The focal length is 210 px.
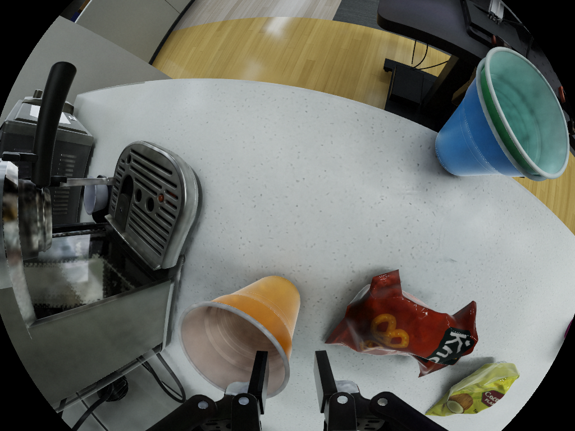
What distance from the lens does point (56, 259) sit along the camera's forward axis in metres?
0.139

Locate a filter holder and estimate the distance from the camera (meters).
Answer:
(50,209), 0.096 meters

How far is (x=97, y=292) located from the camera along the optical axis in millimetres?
151

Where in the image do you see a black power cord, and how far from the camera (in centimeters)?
[121,384], 20.4 centimeters

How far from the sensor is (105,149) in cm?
33.1

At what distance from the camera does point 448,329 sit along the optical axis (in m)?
0.115

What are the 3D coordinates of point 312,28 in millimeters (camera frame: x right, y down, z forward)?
(170, -1277, 1018)

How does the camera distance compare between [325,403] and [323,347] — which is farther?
[323,347]

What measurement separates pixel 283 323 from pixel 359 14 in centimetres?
176.3

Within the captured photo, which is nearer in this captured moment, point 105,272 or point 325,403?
point 325,403

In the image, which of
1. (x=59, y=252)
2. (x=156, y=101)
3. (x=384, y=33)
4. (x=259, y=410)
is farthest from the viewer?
(x=384, y=33)

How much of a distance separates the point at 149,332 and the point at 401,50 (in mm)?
1645

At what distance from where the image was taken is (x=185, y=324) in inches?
5.27

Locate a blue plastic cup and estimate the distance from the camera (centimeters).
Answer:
(473, 133), 9.5 centimeters

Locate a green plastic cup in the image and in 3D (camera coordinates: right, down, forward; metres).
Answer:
[503, 117], at (0.113, -0.051, 0.058)

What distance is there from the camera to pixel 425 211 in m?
0.188

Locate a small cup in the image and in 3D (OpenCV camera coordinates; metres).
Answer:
(92,196), at (-0.407, -0.039, 0.303)

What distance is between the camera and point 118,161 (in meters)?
0.249

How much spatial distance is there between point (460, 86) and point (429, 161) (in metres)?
0.683

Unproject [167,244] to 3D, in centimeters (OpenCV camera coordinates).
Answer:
(-14.4, 3.5, 22.0)

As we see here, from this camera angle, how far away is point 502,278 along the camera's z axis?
0.515ft

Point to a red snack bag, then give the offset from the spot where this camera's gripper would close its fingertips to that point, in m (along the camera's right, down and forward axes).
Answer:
[406, 321], offset (0.099, -0.003, 0.030)

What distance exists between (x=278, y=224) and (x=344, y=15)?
1.634 metres
